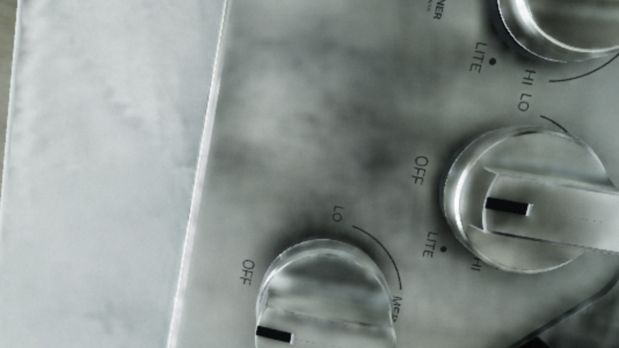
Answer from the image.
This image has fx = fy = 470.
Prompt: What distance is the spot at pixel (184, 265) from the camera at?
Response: 16.3 centimeters.

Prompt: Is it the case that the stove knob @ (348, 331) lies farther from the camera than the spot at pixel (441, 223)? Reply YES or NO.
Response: NO.

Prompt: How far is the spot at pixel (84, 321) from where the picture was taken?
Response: 17.0 centimeters.

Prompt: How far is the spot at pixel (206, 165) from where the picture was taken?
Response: 15.9 centimeters.

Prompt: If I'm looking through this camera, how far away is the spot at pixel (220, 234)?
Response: 16.1 centimeters.

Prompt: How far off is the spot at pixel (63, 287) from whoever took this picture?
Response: 16.8 centimeters.

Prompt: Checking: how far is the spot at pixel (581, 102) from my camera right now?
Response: 15.4 centimeters.

